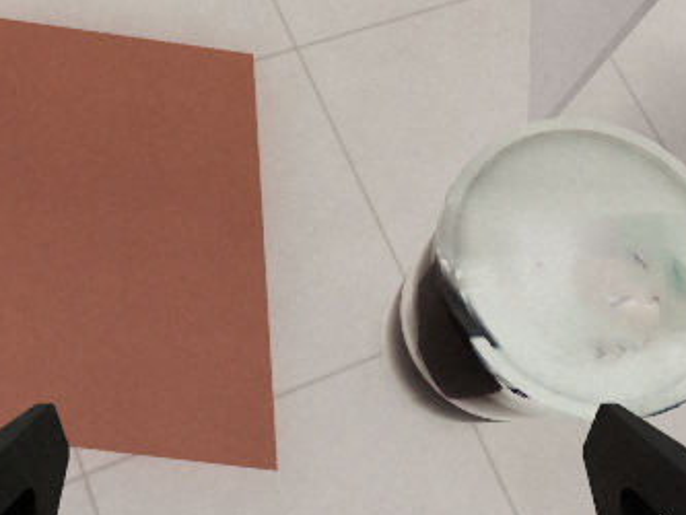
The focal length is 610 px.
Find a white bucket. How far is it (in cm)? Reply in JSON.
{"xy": [588, 272], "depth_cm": 65.4}
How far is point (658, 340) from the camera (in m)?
0.642
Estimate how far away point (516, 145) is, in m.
0.684
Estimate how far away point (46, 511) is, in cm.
10.8
